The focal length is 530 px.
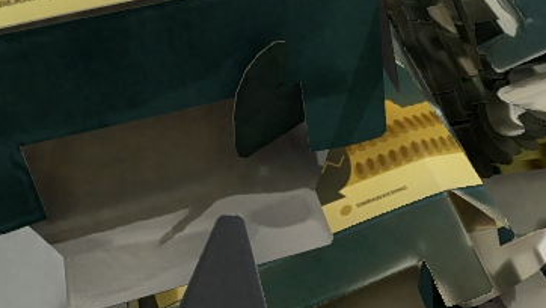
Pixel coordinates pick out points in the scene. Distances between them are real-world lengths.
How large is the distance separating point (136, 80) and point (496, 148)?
237mm

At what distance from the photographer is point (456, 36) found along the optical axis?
33.8 cm

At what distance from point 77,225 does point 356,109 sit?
0.075 metres

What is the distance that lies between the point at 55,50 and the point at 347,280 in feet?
0.485

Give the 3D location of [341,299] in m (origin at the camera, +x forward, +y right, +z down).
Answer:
(0.227, 0.029, 0.062)

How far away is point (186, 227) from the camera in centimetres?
13.1

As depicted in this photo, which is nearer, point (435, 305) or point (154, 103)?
point (154, 103)

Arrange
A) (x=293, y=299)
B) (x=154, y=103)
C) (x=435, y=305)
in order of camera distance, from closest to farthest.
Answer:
(x=154, y=103)
(x=293, y=299)
(x=435, y=305)

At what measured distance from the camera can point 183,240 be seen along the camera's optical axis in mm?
129

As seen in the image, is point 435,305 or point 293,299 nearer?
point 293,299

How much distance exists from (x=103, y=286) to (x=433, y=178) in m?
0.154

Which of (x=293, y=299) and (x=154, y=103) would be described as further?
(x=293, y=299)

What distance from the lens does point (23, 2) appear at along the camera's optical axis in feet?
0.348

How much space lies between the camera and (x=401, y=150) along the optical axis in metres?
0.237

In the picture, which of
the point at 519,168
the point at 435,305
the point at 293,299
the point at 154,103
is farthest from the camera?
the point at 519,168

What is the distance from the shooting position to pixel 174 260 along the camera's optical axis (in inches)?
4.96

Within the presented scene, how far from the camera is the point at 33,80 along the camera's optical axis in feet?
0.353

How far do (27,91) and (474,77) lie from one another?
0.895 feet

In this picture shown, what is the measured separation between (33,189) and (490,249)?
0.181 metres

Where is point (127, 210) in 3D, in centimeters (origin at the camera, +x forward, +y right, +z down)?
(13.3, -3.7, 1.4)

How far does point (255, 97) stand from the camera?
11.9cm

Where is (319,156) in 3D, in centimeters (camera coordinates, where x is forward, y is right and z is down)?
(14.2, 1.2, 0.1)

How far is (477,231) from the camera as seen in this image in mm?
228
